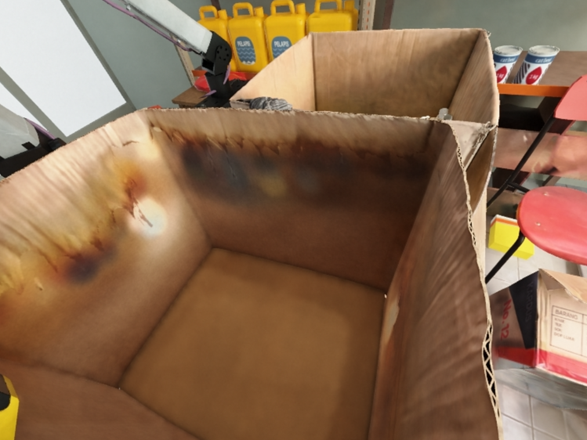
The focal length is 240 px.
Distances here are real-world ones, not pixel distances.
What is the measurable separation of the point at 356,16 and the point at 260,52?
0.533 meters

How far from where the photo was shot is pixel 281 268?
1.729ft

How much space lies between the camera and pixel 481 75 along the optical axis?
1.550ft

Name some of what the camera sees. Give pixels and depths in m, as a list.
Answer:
- cylindrical can (532,62): 0.917 m
- jerry can (255,49): 1.324 m
- red seat (538,213): 0.970 m

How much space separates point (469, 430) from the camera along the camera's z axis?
0.298 ft

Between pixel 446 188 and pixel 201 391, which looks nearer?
pixel 446 188

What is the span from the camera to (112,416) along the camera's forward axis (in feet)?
0.890

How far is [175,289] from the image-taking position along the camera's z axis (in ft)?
1.619

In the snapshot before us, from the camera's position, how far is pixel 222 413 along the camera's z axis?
35.3 centimetres

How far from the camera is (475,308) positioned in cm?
11.2

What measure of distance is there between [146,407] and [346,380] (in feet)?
1.016

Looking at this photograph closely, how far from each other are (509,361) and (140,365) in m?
1.100

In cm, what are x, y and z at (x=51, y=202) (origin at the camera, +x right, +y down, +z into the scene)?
(-28.8, -2.1, 27.9)

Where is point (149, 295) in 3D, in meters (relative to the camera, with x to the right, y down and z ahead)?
(-0.263, 0.137, 0.432)

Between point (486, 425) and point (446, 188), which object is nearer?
point (486, 425)

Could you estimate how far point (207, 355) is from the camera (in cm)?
41.2

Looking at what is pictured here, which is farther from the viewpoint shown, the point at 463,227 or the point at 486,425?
the point at 463,227

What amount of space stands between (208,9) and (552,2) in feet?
5.554
